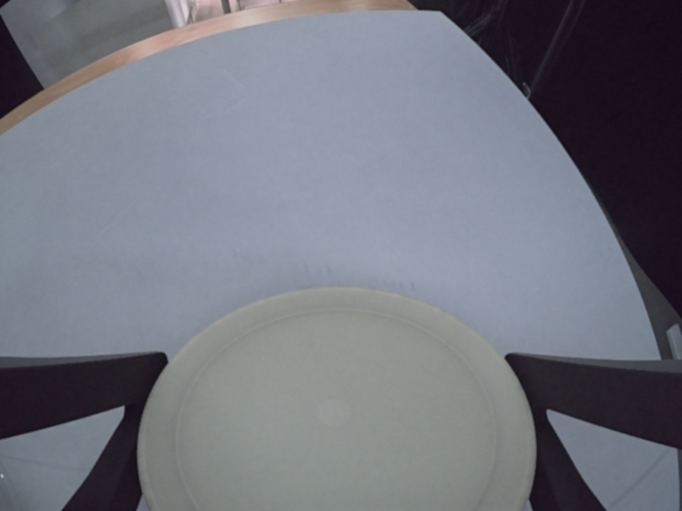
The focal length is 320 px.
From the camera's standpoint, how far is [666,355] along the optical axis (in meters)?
0.702

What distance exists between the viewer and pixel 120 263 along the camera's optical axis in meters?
0.127

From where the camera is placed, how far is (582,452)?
9.3 cm

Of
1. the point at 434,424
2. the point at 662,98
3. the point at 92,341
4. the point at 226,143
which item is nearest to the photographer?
the point at 434,424

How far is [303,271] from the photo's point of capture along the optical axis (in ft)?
0.418

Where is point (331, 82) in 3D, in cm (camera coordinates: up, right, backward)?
(10.8, -0.6, -17.8)

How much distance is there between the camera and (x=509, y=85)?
187 mm

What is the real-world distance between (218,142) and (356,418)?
0.507 feet

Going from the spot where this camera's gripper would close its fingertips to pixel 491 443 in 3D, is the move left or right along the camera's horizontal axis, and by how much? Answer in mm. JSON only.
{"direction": "right", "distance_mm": 29}

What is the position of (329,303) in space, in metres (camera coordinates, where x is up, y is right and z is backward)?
(-0.013, -0.003, -0.084)

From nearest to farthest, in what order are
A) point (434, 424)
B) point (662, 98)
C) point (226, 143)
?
point (434, 424) < point (226, 143) < point (662, 98)

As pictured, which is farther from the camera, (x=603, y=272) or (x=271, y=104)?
(x=271, y=104)

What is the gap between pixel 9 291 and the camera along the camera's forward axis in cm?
11.8

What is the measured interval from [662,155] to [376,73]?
44.19 inches

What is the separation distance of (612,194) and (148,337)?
4.525ft

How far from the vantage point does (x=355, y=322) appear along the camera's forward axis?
7.8 centimetres

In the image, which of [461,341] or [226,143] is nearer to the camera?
[461,341]

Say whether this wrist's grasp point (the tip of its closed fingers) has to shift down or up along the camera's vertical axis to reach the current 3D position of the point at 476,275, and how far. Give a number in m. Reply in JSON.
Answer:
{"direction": "up", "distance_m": 0.021}

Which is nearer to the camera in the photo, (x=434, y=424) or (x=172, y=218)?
(x=434, y=424)

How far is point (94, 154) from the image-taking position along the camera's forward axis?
0.158 meters

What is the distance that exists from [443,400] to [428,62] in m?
0.219

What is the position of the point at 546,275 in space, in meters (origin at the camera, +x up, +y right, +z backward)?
(-0.009, 0.097, -0.128)

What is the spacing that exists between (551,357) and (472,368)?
0.018 m

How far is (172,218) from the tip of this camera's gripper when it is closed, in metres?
0.116

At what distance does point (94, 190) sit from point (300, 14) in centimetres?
26.1

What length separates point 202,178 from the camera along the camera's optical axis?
0.481 ft

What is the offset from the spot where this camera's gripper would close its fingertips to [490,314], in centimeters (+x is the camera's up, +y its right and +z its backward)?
(0.5, 6.4, -5.3)
